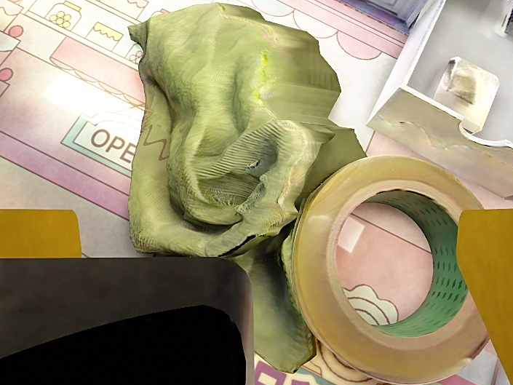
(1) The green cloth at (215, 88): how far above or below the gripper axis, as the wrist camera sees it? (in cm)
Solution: up 2.5 centimetres
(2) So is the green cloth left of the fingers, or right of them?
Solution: left
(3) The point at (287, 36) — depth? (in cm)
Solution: 26.5 centimetres
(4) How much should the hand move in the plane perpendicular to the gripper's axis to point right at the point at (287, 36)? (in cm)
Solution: right 0.8 centimetres and up 5.6 centimetres
